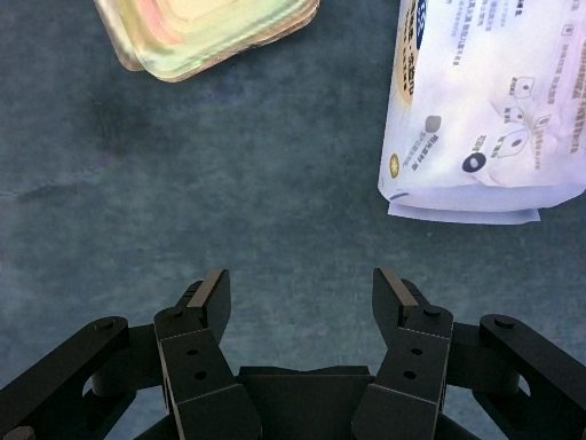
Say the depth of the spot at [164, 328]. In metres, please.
The camera is 0.102 m from the spot at [164, 328].
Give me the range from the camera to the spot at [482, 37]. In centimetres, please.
Looks like 18.1 cm.
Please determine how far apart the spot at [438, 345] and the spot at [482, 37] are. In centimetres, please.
roughly 16.8 cm
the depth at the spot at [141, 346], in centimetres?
Looks like 10.2 cm.
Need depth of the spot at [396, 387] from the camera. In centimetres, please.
6.9 cm or so.
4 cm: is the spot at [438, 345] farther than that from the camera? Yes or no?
yes
